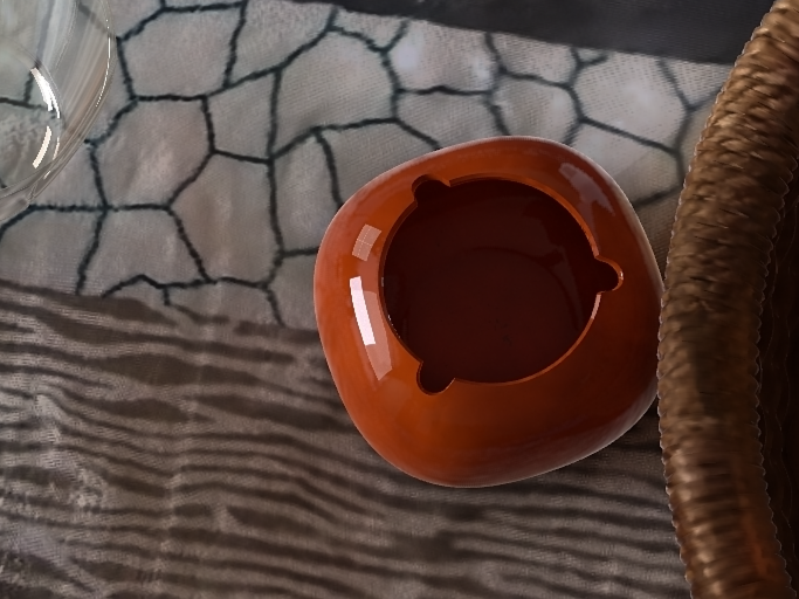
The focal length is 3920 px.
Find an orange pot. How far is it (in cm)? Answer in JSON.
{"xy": [541, 312], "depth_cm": 106.6}
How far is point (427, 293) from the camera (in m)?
1.07
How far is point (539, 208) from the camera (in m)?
1.07
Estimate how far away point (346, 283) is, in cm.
102.3
